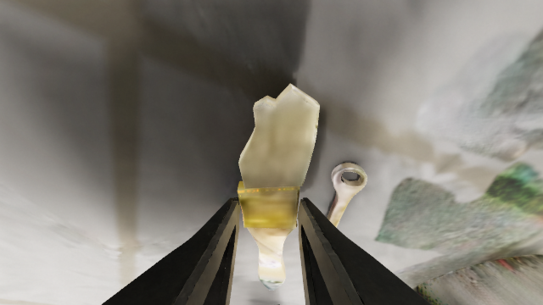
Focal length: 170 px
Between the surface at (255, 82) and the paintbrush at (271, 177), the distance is 5.6 centimetres.
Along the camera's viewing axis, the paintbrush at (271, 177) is 8.3 centimetres out.
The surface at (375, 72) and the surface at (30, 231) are 32.1 centimetres apart.
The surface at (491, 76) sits 10.1 centimetres from the camera.
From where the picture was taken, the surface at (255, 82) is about 10.0 centimetres away.
